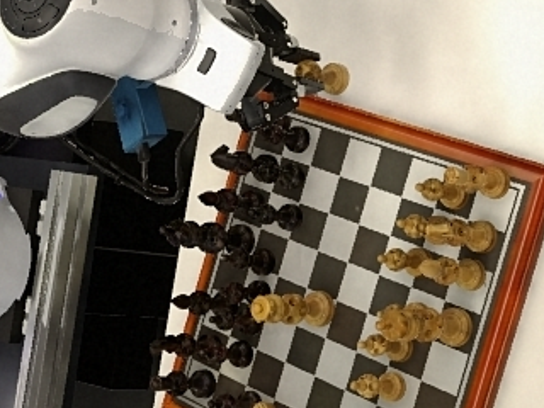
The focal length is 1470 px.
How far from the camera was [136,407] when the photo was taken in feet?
8.644

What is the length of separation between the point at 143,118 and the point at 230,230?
0.328 meters

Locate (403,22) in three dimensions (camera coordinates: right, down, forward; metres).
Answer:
(0.131, -0.180, 1.466)

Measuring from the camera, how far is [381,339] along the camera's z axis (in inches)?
53.83

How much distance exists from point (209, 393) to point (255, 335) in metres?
0.081

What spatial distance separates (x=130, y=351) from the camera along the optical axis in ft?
7.997

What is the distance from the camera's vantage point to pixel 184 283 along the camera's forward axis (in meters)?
1.611

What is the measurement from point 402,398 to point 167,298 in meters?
0.552

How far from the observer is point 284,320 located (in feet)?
4.661

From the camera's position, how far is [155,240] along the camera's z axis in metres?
2.459

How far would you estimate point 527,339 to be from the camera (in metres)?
1.347

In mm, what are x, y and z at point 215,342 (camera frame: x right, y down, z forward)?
(-59, 143, 1539)

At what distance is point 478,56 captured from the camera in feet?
4.621

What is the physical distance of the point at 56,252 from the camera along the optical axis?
159.8 cm

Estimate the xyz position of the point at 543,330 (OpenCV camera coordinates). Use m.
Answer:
(0.242, 0.113, 1.338)
